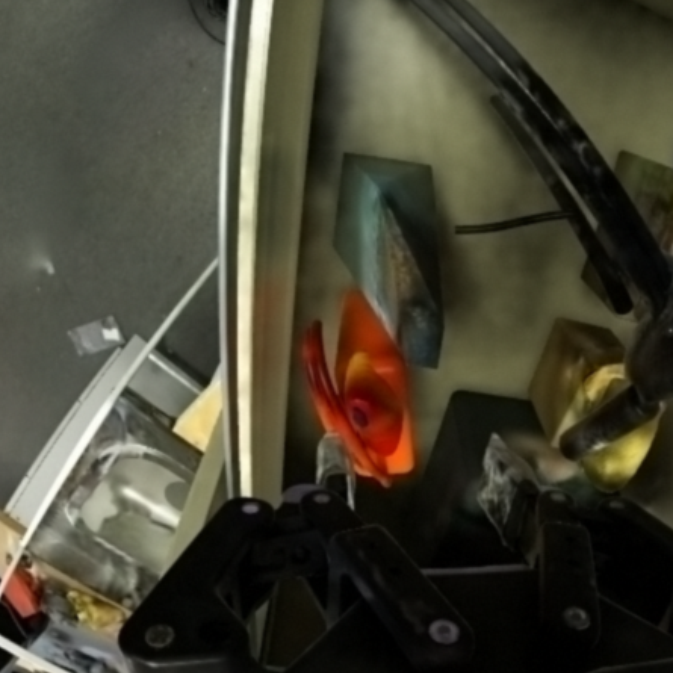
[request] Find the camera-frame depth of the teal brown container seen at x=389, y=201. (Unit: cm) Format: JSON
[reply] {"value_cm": 22.6}
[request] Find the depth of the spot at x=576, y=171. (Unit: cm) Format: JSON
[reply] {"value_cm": 16.8}
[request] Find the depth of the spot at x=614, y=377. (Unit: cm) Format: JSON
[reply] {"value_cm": 29.9}
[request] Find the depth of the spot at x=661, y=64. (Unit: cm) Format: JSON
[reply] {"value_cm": 26.1}
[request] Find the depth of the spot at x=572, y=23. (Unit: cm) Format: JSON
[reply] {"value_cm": 26.0}
